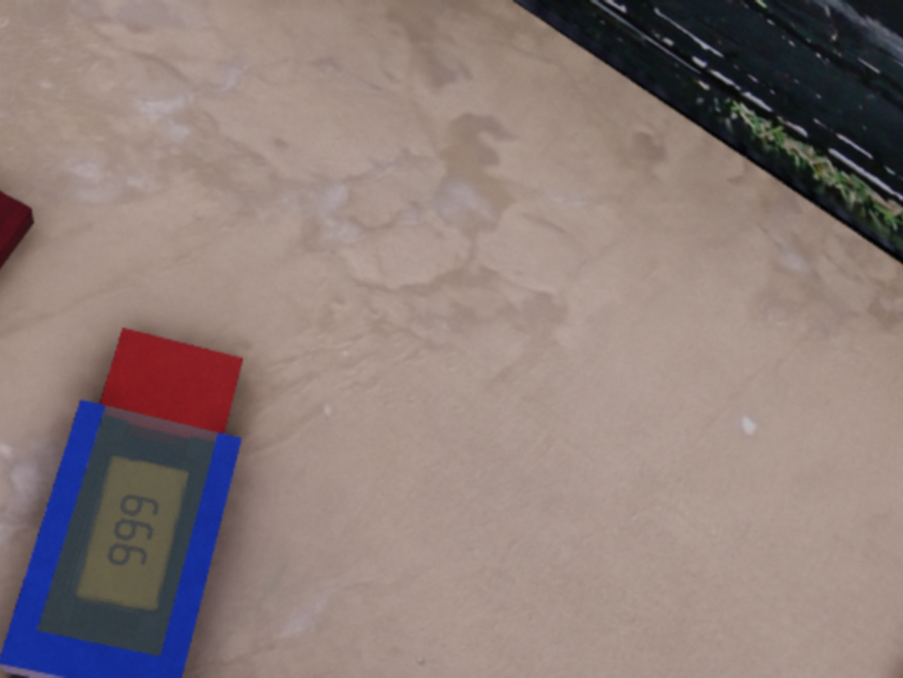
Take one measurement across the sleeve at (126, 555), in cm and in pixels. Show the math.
Physical span ≈ 4.6 cm
Opposite edges: (37, 533), (206, 576)
Apparent span = √((206 − 37)² + (576 − 533)²) = 174 px
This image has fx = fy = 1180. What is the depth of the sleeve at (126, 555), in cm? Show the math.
Depth = focal length × physical span ÷ apparent span = 1180 × 4.6 ÷ 174 = 31.2 cm
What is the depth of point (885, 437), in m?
0.414
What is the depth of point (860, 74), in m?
0.467
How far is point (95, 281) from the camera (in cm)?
36.5
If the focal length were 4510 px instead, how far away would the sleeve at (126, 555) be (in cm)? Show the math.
Depth = focal length × physical span ÷ apparent span = 4510 × 4.6 ÷ 174 = 119.2 cm
